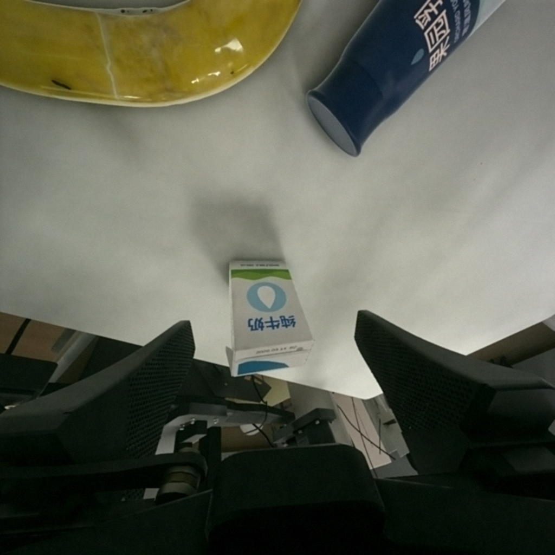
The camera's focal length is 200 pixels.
> What distance separates point (x=114, y=198) from the camera?
1: 15.7 centimeters
2: 11.2 centimeters
1
> Let me know the depth of point (x=136, y=316).
1: 11.6 centimeters
2: 24.3 centimeters
3: 50.6 centimeters
2
> From where the camera is, is point (x=342, y=103) the more distant one compared to point (x=149, y=227)?
1: No
2: Yes
1
> i need the depth for point (x=533, y=267)
1: 7.6 centimeters
2: 16.6 centimeters
3: 79.3 centimeters
4: 36.3 centimeters
4
> Relative to the camera, is point (x=166, y=378) nearer than point (x=62, y=157)?
1: No
2: Yes
2
> Work out how far point (x=136, y=316) is from point (x=149, y=227).
1: 21.6 centimeters
2: 12.6 centimeters
2
